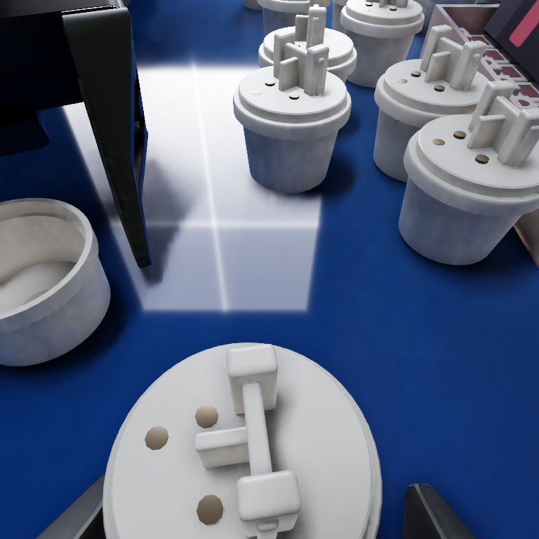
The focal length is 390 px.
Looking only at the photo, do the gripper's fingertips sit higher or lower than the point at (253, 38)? Lower.
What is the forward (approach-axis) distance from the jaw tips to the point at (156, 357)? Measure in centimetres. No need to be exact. 4 cm.
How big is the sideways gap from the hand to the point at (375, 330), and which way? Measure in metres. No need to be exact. Right by 0.04 m.
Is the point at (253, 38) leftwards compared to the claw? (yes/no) Yes.
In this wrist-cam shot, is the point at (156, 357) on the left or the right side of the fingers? Left.
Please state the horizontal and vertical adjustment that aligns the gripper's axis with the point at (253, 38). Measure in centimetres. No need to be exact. Left by 2 cm, then up by 13 cm.
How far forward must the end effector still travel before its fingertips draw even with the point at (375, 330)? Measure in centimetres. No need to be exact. 5 cm.
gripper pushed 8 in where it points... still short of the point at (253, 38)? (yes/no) Yes.
